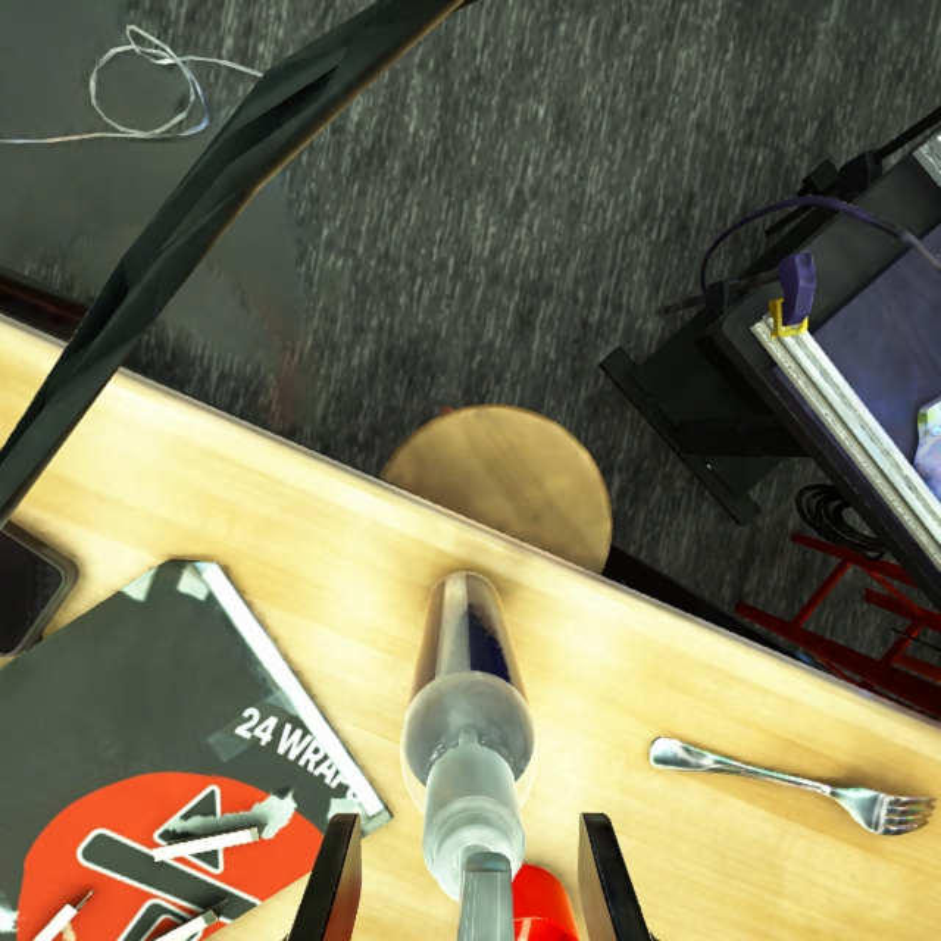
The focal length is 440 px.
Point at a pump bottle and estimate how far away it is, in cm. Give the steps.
Position in the image: (478, 699)
Edges: (399, 756), (537, 756)
Span in the image = 537 − 399 = 138 px
Physical span ≈ 4.4 cm
Depth = focal length × physical span / span in the image = 440 × 4.4 / 138 = 14.0 cm
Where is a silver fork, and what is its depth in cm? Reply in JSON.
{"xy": [872, 815], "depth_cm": 28.5}
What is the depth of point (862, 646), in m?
1.303
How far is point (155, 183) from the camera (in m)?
1.218
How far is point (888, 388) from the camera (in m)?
0.468
